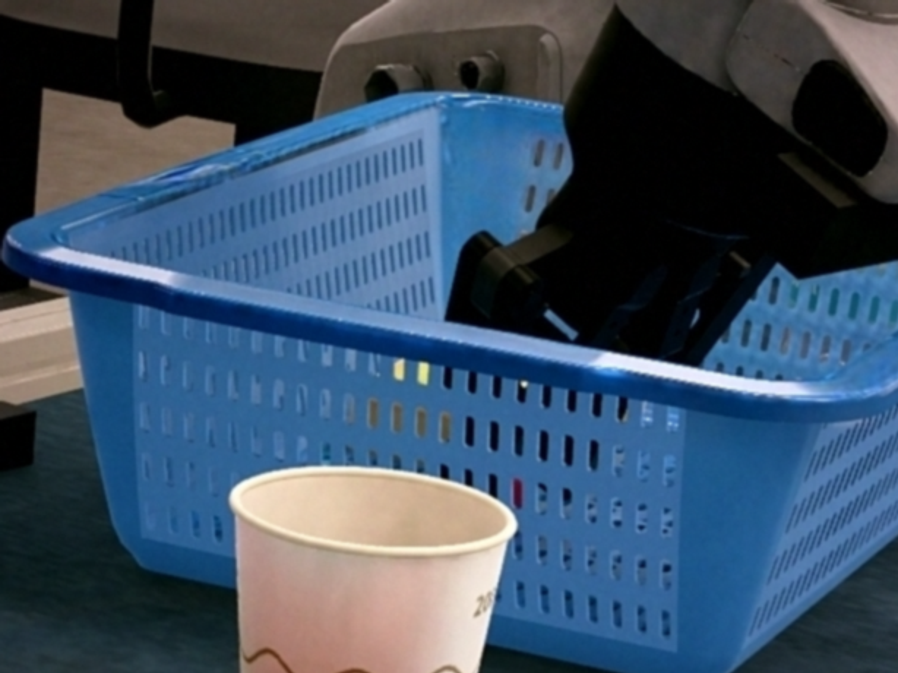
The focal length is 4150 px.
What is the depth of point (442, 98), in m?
1.457
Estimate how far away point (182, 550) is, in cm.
121.3
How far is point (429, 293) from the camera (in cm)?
144.6
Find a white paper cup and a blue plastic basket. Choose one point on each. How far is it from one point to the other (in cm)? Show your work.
White paper cup: pixel (319, 623), depth ≈ 100.7 cm
Blue plastic basket: pixel (805, 511), depth ≈ 117.2 cm
Gap across the image ≈ 13.0 cm
Depth gap = 117.2 − 100.7 = 16.5 cm
Distance = √(gap across the image² + depth gap²) = √(13.0² + 16.5²) = 21.0 cm
